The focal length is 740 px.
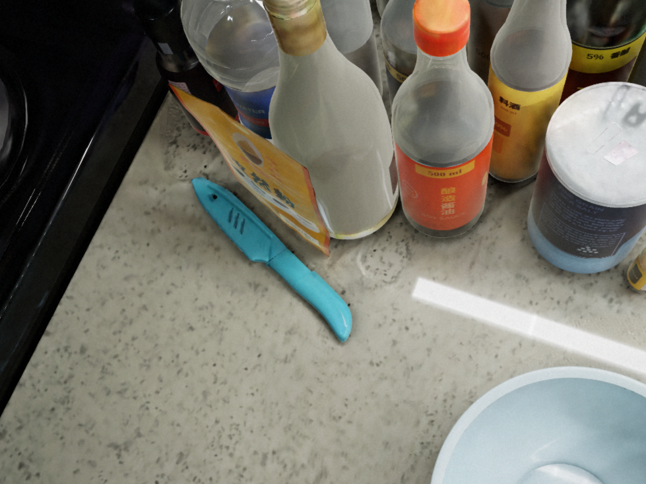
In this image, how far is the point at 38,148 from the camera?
633mm

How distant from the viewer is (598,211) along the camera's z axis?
18.15 inches

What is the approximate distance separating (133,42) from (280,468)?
38.0 cm

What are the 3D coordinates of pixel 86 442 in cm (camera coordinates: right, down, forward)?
(-18.8, 16.0, 58.7)

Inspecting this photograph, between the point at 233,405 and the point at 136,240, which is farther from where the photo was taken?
the point at 136,240

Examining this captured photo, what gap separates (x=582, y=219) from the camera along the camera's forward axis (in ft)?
1.576

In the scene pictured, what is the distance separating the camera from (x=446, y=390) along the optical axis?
55.8 cm

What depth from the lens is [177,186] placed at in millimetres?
656

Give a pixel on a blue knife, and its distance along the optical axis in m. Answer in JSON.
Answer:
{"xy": [311, 293], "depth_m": 0.588}

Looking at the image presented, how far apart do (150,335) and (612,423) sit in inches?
14.16

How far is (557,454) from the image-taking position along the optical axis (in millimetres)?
519

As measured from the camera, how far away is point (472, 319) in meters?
0.573

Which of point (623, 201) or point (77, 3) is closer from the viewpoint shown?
point (623, 201)

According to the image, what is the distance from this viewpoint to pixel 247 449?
56.5cm

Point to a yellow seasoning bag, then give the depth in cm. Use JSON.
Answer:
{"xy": [252, 157], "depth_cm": 50.6}

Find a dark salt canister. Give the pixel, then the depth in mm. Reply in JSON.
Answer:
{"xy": [601, 166], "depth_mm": 457}

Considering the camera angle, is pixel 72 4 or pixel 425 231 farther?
pixel 72 4

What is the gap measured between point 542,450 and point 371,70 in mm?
318

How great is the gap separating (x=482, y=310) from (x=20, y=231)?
14.74 inches

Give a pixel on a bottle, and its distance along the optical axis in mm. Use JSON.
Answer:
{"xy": [429, 178], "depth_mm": 495}

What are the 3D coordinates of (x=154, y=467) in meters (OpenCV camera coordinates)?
(-0.131, 0.175, 0.571)
